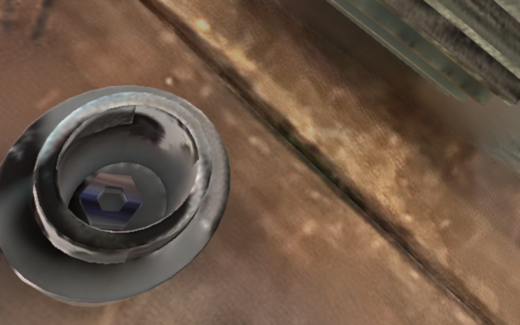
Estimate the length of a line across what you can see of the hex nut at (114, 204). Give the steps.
Real size ≈ 1.9 cm
Edge pixels: (90, 182), (130, 219)
Apparent size = √((130 - 90)² + (219 - 182)²) = 54 px
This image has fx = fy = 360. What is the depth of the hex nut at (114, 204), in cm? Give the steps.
Distance = focal length · real size / apparent size = 360 · 1.9 / 54 = 12.7 cm
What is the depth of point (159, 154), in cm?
13.2
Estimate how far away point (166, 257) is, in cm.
10.4
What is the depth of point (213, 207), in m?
0.116
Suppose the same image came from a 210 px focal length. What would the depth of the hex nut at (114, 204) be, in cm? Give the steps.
Distance = focal length · real size / apparent size = 210 · 1.9 / 54 = 7.4 cm
